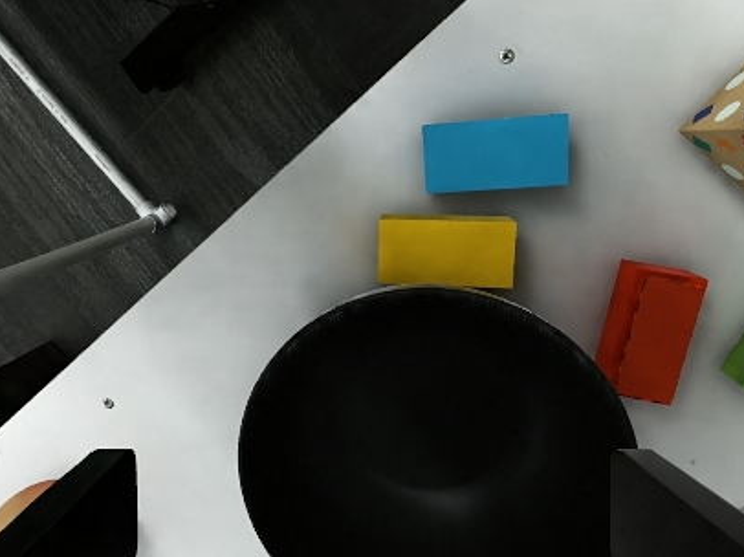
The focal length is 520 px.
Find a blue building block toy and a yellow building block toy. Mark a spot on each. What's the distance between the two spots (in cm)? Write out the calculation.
Blue building block toy: pixel (534, 141), depth ≈ 23.6 cm
Yellow building block toy: pixel (437, 250), depth ≈ 25.1 cm
Difference in the image plane ≈ 6.4 cm
Depth difference = 25.1 - 23.6 = 1.5 cm
Straight-line distance = √(difference in the image plane² + depth difference²) = √(6.4² + 1.5²) = 6.6 cm
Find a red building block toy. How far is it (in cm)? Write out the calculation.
Position in the image: (638, 314)
Opposite edges: (631, 397), (665, 266)
Apparent size = √((665 - 631)² + (397 - 266)²) = 135 px
Actual size ≈ 6.5 cm
Distance from the camera = focal length × actual size / apparent size = 520 × 6.5 / 135 = 25.0 cm
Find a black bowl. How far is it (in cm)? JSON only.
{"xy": [490, 519], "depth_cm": 28.0}
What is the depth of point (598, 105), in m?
0.25
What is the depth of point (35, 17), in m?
1.15
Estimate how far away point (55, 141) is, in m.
1.20
